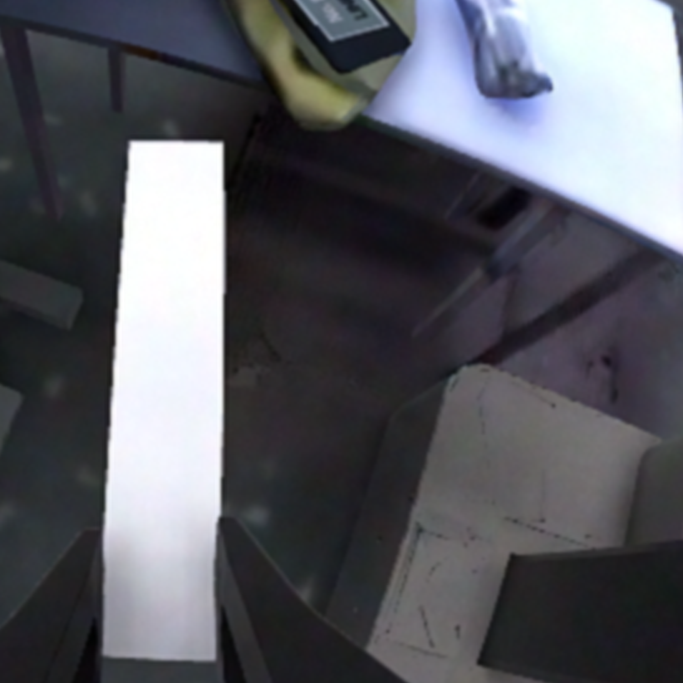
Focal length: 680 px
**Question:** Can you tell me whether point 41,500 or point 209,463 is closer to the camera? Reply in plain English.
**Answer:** Point 209,463, I think.

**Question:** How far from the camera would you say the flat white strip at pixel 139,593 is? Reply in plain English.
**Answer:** The depth is 4.1 inches.

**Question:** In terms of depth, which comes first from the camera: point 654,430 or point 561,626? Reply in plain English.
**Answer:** I'd say point 561,626.

